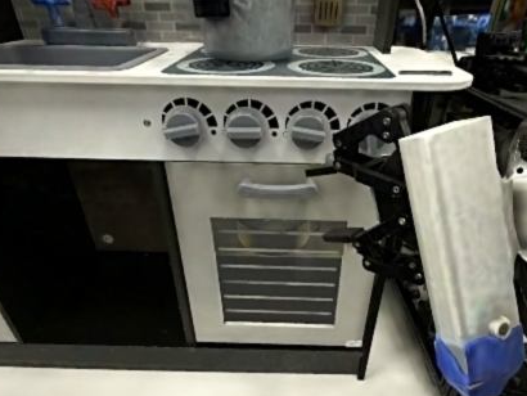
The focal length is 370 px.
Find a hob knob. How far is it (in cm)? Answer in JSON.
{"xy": [248, 126], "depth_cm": 41.2}
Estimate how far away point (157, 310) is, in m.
0.707
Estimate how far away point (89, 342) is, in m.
0.641
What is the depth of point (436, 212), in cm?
16.3
